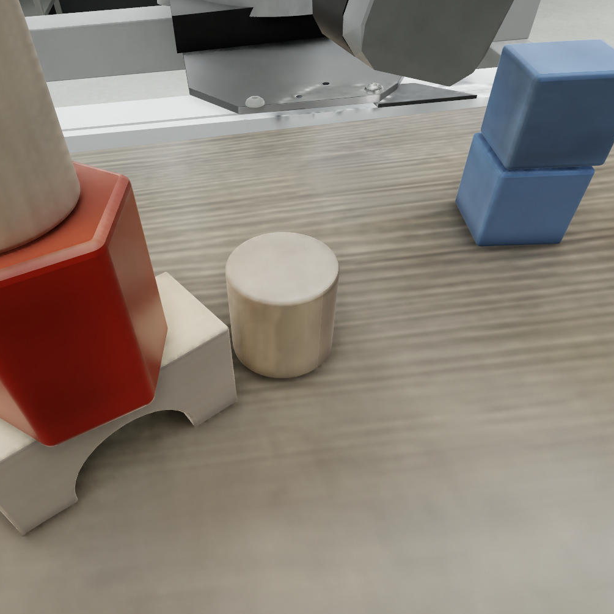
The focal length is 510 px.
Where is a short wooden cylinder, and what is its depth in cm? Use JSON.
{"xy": [300, 318], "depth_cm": 12.5}
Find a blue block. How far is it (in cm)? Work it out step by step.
Location: (547, 105)
Endpoints: (553, 41), (559, 167)
Size in the image = sqrt((559 - 553)^2 + (167 - 41)^2) = 126 px
Physical size: about 3.7 cm
Depth = focal length * physical size / size in the image = 510 * 3.7 / 126 = 15.0 cm
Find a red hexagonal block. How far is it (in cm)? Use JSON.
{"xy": [27, 314], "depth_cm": 7.7}
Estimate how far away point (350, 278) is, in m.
0.169
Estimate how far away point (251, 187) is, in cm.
21.2
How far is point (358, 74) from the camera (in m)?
0.296
